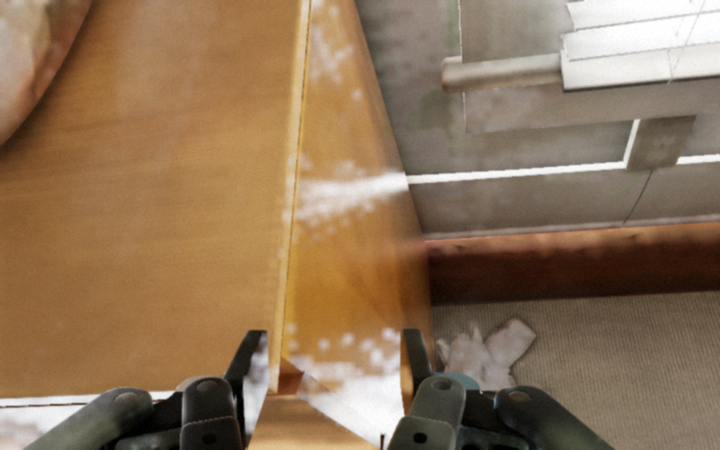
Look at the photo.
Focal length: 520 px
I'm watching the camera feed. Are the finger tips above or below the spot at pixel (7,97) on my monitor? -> Below
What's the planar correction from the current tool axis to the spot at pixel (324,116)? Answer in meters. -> Left by 0.019 m / up by 0.080 m
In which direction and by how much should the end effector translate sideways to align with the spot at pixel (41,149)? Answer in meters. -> Left by 0.212 m
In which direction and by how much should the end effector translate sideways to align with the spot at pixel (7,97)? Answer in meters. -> Left by 0.219 m
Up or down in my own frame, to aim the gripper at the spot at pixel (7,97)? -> Up
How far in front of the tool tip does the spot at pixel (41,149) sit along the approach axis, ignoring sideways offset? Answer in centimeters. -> About 19.4 cm
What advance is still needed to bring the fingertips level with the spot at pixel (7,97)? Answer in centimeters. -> About 17.7 cm
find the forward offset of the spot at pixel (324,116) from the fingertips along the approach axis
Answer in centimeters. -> About 24.9 cm
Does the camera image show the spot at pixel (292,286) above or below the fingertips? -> Above
